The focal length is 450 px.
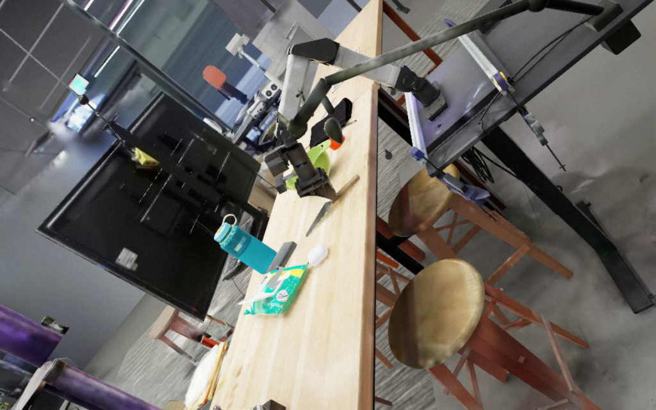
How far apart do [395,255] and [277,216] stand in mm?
829

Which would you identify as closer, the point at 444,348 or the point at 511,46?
the point at 444,348

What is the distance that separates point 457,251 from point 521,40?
0.995m

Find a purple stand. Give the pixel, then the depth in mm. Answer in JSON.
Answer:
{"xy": [88, 394], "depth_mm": 804}

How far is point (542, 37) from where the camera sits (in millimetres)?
1162

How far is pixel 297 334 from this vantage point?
111.1 cm

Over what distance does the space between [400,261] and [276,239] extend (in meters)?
0.967

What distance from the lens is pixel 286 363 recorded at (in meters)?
1.068

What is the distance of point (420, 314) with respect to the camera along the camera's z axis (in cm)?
130.0

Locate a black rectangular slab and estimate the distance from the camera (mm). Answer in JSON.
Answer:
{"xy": [280, 257], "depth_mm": 1469}

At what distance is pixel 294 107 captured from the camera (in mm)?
1283

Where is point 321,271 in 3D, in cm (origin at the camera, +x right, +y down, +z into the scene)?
(-1.8, 17.8, 121.9)

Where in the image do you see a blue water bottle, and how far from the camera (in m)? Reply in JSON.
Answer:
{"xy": [261, 254], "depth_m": 1.508}

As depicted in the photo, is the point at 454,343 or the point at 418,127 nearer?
the point at 454,343

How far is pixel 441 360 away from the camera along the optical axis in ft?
3.773

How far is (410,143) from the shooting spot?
1999 millimetres

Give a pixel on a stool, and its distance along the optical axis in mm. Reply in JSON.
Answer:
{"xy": [427, 307], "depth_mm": 1293}

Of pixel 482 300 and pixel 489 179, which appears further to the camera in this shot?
pixel 489 179

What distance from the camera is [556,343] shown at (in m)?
1.362

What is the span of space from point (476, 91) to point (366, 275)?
589 mm

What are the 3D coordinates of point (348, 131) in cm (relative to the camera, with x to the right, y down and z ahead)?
(8.1, -28.7, 177.5)
